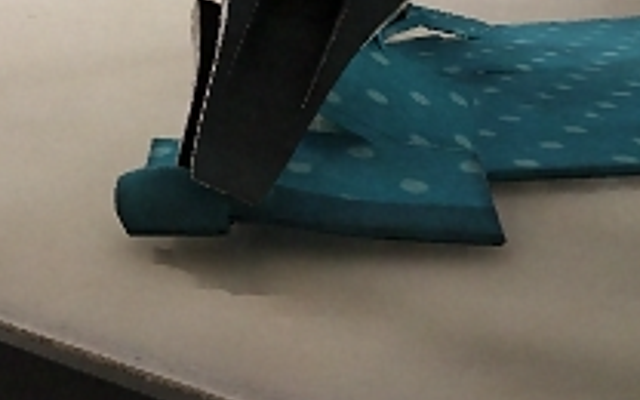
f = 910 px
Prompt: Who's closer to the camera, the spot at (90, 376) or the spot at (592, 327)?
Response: the spot at (90, 376)

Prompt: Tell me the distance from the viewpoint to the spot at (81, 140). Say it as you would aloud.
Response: three hundred eighty-four millimetres

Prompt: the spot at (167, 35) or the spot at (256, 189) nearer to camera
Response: the spot at (256, 189)

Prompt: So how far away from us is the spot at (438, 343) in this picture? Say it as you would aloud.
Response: two hundred twenty-three millimetres

